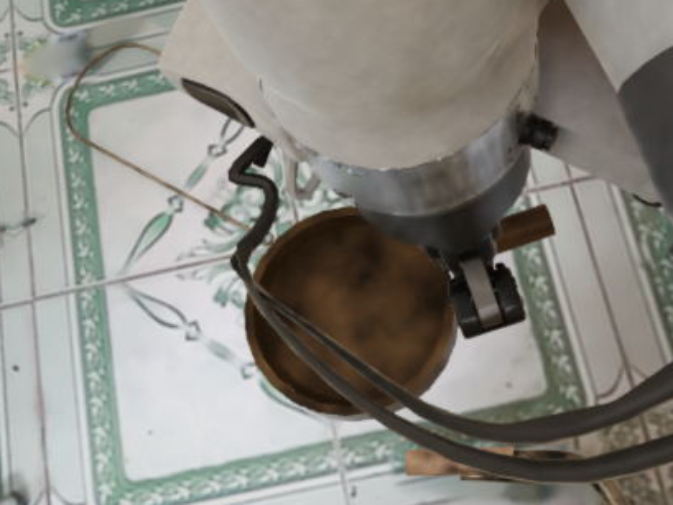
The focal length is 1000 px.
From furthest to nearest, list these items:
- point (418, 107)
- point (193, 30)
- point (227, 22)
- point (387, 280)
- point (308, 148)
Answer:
point (387, 280) → point (193, 30) → point (308, 148) → point (418, 107) → point (227, 22)

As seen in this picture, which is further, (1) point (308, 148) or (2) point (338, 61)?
(1) point (308, 148)

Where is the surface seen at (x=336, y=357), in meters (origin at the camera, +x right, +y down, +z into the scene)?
(0.000, 0.055, 0.522)

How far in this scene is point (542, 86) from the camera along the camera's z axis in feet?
1.08

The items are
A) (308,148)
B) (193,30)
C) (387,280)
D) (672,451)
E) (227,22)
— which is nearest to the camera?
(672,451)

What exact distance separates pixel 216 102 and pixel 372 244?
196mm

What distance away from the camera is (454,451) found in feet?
0.75

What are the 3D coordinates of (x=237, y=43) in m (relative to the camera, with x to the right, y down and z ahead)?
(-0.024, -0.052, 0.247)

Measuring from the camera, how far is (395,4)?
0.21 metres

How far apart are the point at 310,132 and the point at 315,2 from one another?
0.09m

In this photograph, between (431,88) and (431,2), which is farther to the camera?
(431,88)

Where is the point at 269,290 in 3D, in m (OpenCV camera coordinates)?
(-0.036, 0.020, 0.541)

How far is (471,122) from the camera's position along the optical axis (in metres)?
0.28

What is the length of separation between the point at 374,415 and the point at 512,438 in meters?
0.05

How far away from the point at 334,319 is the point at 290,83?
28.8 cm

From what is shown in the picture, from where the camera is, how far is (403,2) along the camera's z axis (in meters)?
0.21

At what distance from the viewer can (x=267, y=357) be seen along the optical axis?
1.711 feet

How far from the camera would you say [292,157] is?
1.116 ft

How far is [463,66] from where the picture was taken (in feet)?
0.82

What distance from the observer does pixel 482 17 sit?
23.7 centimetres

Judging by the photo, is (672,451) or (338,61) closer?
(672,451)

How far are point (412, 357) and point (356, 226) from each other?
79 mm

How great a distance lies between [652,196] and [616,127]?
0.091 feet
